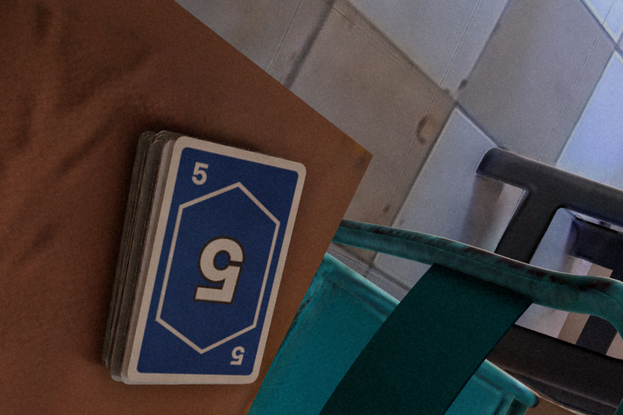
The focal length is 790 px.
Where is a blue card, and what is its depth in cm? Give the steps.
Position in the image: (225, 340)
Endpoints: (190, 382), (242, 149)
Apparent span = √((242 − 190)² + (382 − 149)²) = 239 px
Real span ≈ 8.3 cm
Depth = focal length × real span / apparent span = 790 × 8.3 / 239 = 27.4 cm
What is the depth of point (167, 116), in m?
0.27
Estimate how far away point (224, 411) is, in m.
0.32
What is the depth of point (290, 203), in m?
0.28
